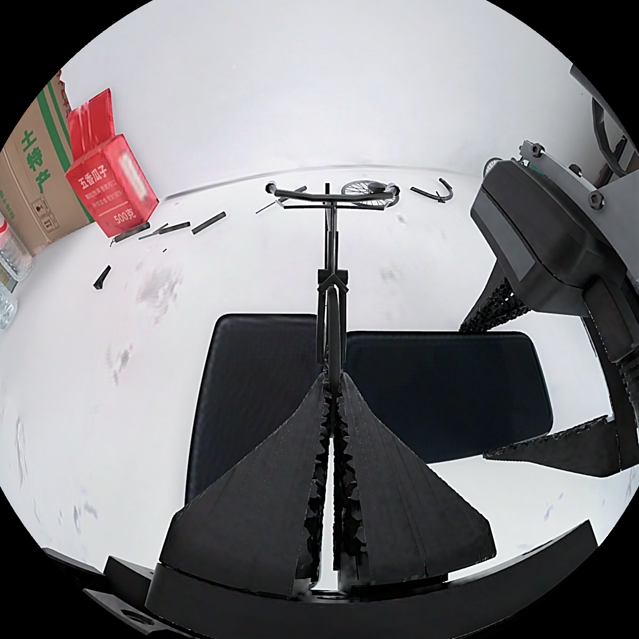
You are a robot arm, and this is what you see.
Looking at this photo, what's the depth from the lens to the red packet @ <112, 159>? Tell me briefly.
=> 6.9 inches, roughly.
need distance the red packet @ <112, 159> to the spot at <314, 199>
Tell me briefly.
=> It comes to 11.7 inches.
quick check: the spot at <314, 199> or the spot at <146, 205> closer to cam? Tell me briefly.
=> Closer: the spot at <314, 199>
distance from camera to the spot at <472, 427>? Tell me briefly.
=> It's 4.4 inches away.
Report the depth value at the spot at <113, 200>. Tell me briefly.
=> Roughly 8.4 inches.
